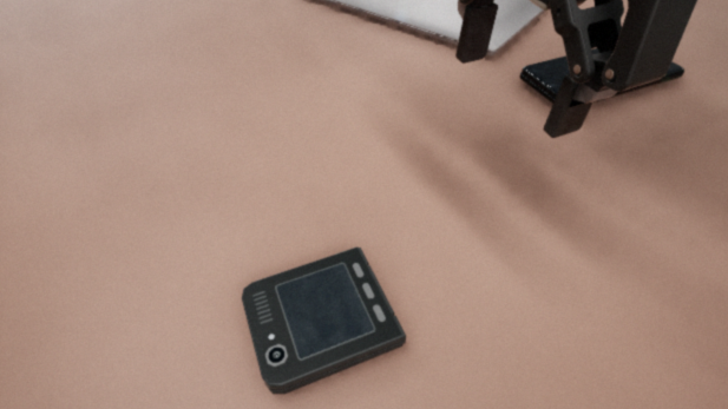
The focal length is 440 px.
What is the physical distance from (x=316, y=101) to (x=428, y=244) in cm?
20.8

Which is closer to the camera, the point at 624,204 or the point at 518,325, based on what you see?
the point at 518,325

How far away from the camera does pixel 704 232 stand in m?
0.328

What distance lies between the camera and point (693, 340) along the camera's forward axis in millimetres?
271

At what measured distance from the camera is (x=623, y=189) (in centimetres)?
35.9

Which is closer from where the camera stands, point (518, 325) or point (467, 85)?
point (518, 325)

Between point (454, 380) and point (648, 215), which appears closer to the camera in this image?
point (454, 380)

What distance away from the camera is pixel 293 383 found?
24.4cm

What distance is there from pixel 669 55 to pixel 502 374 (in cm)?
18.4

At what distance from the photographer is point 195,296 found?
0.972ft

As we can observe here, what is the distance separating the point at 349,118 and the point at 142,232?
0.211 meters

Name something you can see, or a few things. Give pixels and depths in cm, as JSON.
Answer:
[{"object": "small black gadget", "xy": [295, 315], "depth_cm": 26.7}]

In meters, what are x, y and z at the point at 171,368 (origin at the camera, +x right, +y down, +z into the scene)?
(-0.115, 0.098, 0.263)

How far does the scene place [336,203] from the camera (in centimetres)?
35.3

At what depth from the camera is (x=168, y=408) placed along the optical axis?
0.247 metres

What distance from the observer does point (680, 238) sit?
0.324 m

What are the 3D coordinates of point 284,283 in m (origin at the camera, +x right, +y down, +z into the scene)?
(-0.051, 0.051, 0.283)

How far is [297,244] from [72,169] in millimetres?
225
